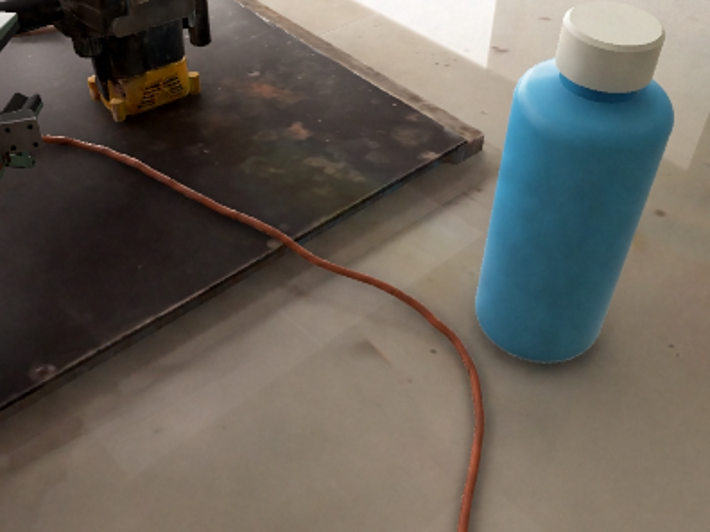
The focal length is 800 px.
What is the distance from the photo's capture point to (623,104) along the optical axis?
1.698 feet

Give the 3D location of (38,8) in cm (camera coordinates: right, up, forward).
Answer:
(-28.6, 23.4, 74.4)

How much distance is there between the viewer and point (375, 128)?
2.869ft

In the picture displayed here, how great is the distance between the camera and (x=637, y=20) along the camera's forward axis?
51.0 centimetres

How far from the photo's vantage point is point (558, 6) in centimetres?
116.0

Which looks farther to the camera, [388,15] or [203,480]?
[388,15]

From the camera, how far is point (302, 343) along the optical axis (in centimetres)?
68.5

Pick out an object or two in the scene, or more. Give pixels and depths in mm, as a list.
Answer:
- cord (289, 242): 727 mm
- blue water flask (556, 300): 608 mm

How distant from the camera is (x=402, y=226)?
2.616 ft

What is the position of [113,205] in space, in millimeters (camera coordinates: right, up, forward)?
(-227, 58, 772)

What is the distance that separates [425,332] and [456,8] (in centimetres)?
62.7

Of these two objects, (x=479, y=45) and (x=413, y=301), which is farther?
(x=479, y=45)

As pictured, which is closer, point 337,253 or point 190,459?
point 190,459

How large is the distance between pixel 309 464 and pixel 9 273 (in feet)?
1.037

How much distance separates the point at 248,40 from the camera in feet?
3.292

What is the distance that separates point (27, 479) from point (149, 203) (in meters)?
0.286

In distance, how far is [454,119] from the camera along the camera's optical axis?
0.899m

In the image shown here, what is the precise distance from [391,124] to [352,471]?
424 millimetres
